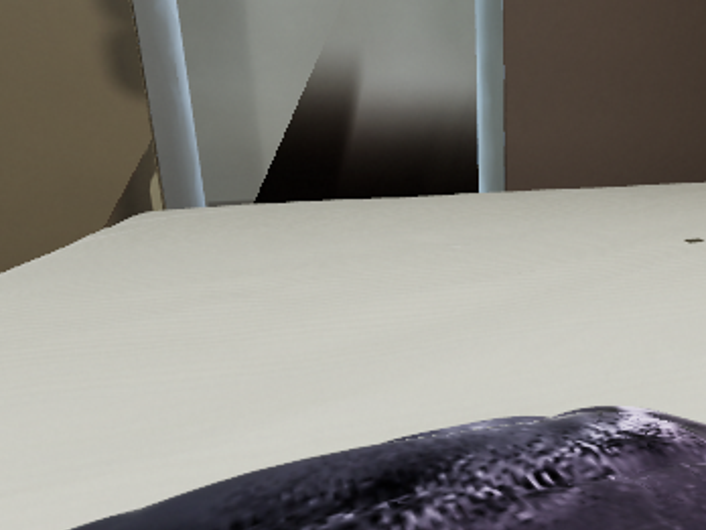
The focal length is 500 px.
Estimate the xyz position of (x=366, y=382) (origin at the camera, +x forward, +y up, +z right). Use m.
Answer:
(0.383, -0.082, 0.022)

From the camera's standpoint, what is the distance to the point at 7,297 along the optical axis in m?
0.695

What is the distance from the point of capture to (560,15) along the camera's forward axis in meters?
1.386

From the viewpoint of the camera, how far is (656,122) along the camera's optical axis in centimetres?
145.8

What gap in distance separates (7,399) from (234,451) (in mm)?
188

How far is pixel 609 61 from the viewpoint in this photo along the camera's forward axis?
1.413 m

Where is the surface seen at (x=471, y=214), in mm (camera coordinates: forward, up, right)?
(925, 99, 244)

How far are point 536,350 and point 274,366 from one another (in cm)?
20.7

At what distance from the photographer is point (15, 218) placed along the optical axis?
1626 millimetres

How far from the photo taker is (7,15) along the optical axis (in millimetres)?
1486

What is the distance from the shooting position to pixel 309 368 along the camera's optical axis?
427 mm

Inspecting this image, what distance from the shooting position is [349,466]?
0.551 feet

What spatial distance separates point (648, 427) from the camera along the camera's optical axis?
170mm

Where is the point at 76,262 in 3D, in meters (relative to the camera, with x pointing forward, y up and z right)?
(0.839, 0.011, -0.331)

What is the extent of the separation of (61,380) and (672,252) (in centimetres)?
64.3
